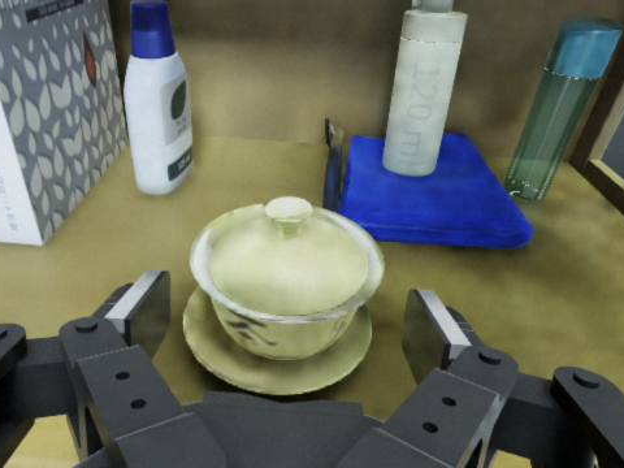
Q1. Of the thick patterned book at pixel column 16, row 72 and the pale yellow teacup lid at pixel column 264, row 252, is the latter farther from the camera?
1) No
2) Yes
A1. 1)

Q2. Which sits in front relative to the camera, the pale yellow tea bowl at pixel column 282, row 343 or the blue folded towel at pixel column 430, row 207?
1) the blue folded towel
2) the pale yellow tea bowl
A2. 2)

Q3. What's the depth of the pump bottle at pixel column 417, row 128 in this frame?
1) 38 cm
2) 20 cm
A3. 1)

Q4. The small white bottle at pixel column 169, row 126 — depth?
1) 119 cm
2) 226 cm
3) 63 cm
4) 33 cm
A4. 4)

